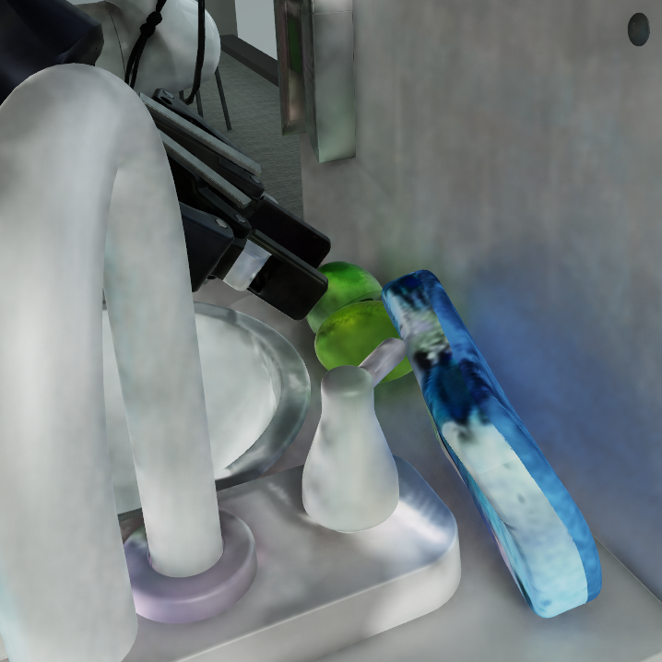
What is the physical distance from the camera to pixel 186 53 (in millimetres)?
1009

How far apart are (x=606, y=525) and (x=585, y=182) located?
10.6cm

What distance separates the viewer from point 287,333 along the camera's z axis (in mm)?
397

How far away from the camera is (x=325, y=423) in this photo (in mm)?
247

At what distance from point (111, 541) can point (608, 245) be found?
0.535 ft

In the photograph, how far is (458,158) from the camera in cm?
30.5

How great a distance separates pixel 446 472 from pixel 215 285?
17.6 cm

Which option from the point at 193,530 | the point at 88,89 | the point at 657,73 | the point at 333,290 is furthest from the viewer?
the point at 333,290

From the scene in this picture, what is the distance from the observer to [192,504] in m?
0.229

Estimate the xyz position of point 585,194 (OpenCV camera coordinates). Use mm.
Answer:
(71, -38, 245)

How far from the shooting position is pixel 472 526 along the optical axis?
0.286 meters

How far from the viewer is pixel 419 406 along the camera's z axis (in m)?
0.345

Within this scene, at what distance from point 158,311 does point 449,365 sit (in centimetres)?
9.1

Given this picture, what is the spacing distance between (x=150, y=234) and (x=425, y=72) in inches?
6.30

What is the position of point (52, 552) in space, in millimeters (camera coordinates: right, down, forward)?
(-37, 29, 122)

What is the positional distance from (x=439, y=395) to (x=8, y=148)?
0.476 ft

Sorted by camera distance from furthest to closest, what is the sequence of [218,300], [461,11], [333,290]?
[218,300]
[333,290]
[461,11]

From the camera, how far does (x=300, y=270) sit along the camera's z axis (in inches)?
14.02

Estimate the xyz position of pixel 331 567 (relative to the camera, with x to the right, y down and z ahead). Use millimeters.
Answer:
(0, 65, 251)

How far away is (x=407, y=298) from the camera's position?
11.36 inches

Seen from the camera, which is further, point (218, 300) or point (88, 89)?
point (218, 300)

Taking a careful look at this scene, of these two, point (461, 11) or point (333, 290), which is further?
point (333, 290)

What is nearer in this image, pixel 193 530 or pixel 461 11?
pixel 193 530
